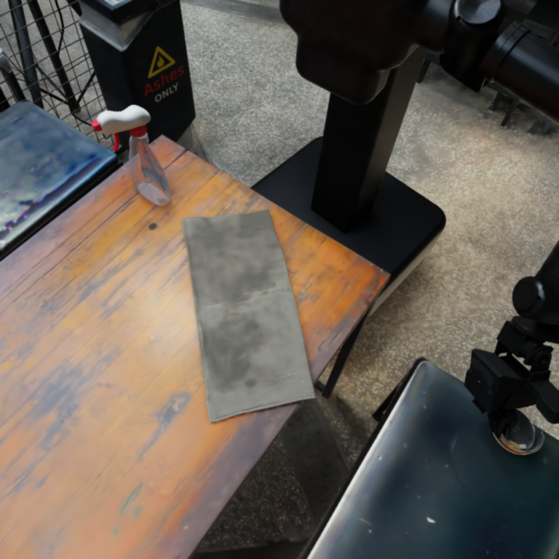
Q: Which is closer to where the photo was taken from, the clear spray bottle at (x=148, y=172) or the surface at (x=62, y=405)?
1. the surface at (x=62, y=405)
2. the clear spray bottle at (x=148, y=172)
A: 1
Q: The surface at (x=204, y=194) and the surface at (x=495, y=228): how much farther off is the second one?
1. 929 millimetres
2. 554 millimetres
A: 1
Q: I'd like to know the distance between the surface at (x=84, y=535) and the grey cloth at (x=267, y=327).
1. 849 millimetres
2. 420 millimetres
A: 2
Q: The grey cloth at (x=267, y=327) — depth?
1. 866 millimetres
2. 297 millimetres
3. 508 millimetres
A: 1
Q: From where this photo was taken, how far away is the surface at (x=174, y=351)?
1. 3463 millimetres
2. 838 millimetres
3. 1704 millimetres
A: 2
